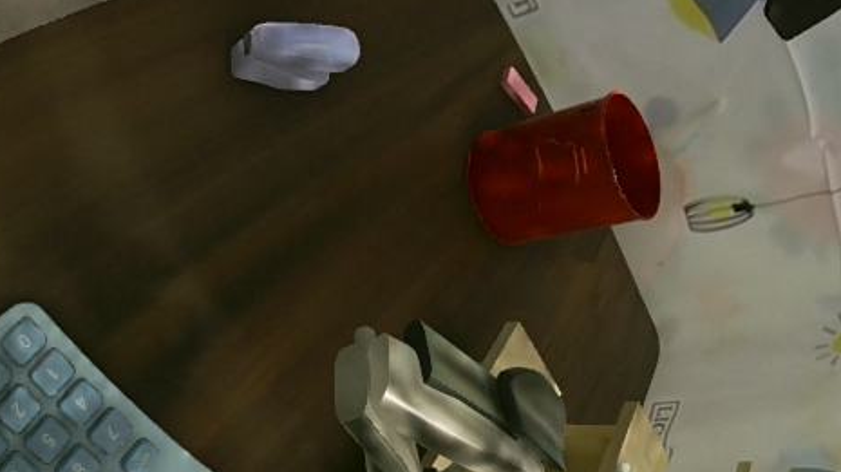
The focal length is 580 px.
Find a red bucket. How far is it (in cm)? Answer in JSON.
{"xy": [561, 169], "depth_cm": 38.8}
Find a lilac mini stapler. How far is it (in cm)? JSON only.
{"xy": [279, 53], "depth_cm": 29.5}
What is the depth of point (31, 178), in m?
0.215
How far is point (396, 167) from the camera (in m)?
0.392
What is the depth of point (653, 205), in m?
0.417
